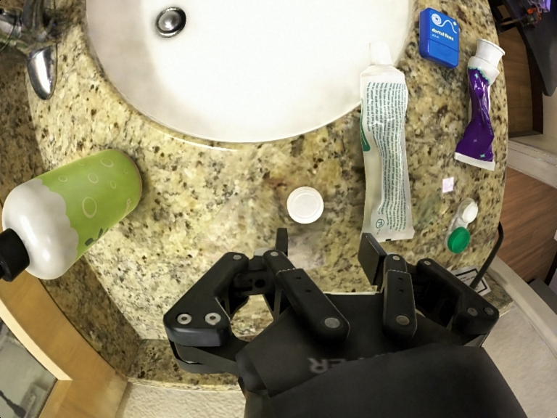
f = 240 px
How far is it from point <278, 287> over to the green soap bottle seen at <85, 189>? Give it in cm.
14

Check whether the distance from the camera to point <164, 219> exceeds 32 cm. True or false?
false

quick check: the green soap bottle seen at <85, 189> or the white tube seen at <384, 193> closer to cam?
green soap bottle

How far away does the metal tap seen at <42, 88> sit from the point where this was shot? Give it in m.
0.14

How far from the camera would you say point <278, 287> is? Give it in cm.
10

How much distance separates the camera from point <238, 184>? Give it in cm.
20

